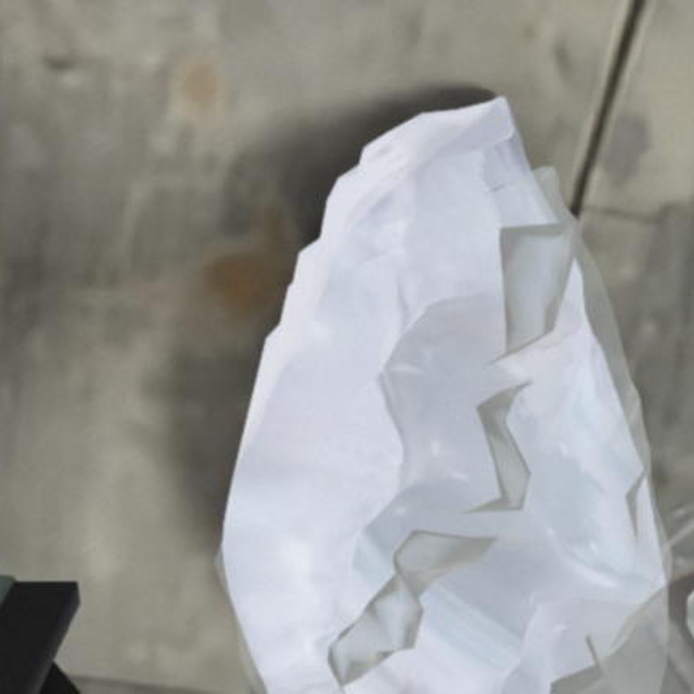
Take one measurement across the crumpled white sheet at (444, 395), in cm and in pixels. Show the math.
Real size: about 8.6 cm
Edge pixels: (252, 395), (638, 395)
Size in the image = 638 - 252 = 386 px
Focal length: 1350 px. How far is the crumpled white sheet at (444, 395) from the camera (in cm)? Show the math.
Depth = focal length * real size / size in the image = 1350 * 8.6 / 386 = 30.1 cm
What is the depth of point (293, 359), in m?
0.263
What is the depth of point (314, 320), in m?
0.261
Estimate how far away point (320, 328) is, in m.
0.262
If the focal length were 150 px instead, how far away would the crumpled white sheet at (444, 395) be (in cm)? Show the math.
Depth = focal length * real size / size in the image = 150 * 8.6 / 386 = 3.3 cm
